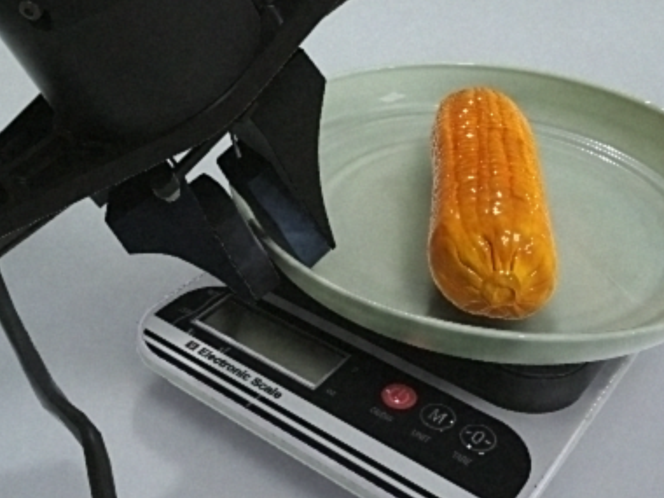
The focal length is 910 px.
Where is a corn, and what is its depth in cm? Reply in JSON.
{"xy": [469, 147], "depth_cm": 31.5}
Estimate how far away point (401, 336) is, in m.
0.28
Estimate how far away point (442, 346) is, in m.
0.27
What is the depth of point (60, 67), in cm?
20.9
